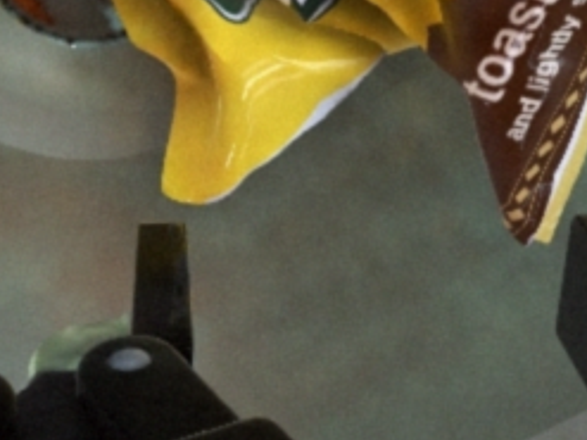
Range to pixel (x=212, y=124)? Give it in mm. Looks like 206 millimeters.
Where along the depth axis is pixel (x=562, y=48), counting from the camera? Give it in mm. Roughly 185 millimeters from the viewpoint.
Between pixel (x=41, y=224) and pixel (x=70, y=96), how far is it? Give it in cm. I get 3.0 centimeters.
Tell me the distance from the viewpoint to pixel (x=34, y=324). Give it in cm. Roughly 26.0 centimeters.
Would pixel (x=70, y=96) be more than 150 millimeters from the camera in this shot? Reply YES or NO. YES
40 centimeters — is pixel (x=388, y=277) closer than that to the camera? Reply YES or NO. YES
